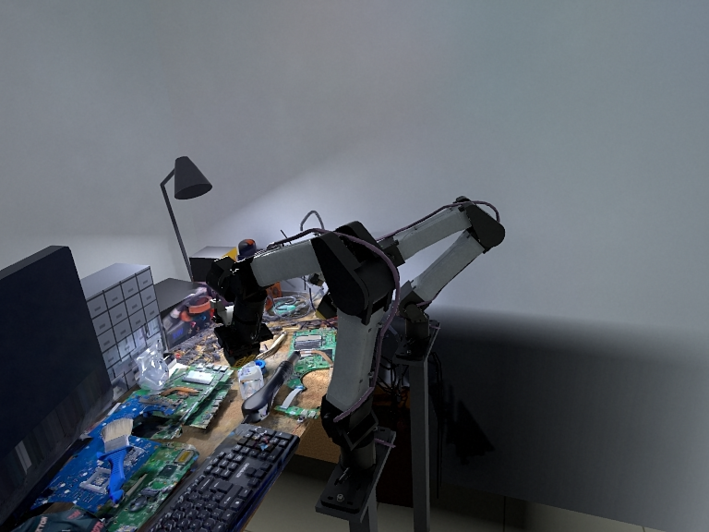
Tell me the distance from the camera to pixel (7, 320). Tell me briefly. About 71.9 centimeters.
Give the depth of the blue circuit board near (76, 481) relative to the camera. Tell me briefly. Close to 83.1 centimeters.
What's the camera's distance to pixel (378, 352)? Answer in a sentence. It's 74.6 centimeters away.
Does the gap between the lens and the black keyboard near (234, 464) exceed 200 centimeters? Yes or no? no
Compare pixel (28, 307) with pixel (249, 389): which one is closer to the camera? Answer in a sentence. Pixel (28, 307) sits closer.
